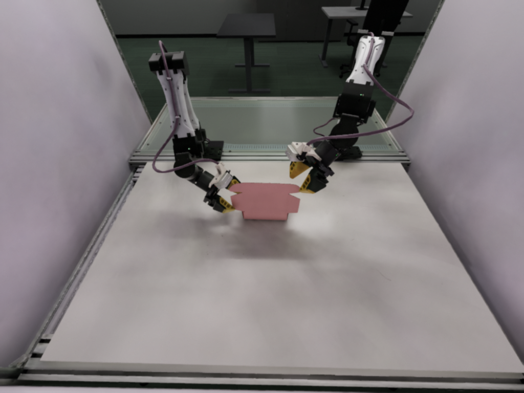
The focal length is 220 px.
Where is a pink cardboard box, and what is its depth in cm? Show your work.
Position in the image: (262, 198)
Endpoints: (231, 201), (299, 201)
Size in the image = 299 - 231 = 68 px
True size: about 21.2 cm
Distance = focal length * true size / size in the image = 220 * 21.2 / 68 = 68.6 cm
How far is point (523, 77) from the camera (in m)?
0.534
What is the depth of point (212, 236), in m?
0.714
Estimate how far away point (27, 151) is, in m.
0.558
